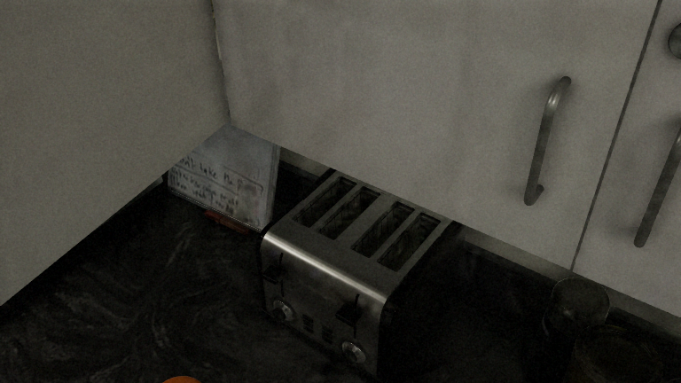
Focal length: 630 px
Depth reading at the red marker at x=228, y=222?
A) 49.1 inches
B) 28.5 inches
C) 84.4 inches
-> A) 49.1 inches
How far does the spot at pixel x=500, y=309 lie from the point of view of this shot?
A) 20.4 inches
B) 42.8 inches
-> B) 42.8 inches
How far into the scene is the spot at pixel x=575, y=77, counting from the camera?
A) 34.1 inches
B) 17.6 inches
C) 9.1 inches
-> B) 17.6 inches
Find the depth of the spot at pixel x=136, y=220.
A) 50.1 inches
B) 90.3 inches
C) 163.0 inches
D) 294.0 inches
-> A) 50.1 inches
